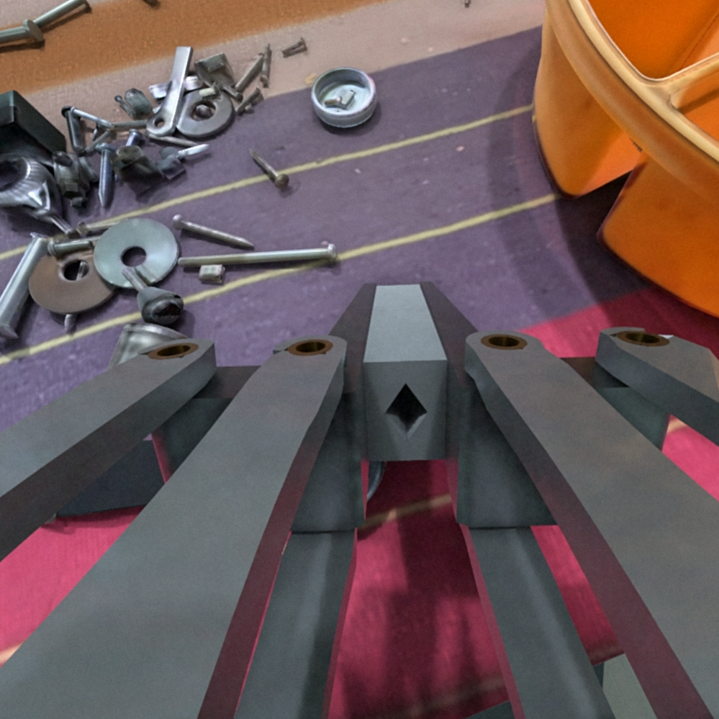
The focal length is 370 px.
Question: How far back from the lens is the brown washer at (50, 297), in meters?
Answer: About 0.128 meters from the camera.

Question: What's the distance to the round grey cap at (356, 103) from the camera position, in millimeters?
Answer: Roughly 156 millimeters from the viewpoint.

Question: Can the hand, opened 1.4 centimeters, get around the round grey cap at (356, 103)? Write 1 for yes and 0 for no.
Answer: 0

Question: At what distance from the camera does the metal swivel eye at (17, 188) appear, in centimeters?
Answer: About 13.4 centimeters from the camera.

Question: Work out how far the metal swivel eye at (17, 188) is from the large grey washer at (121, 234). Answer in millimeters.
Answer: Around 40 millimeters, point to point.

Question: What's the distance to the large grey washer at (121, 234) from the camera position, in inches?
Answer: About 5.4 inches.

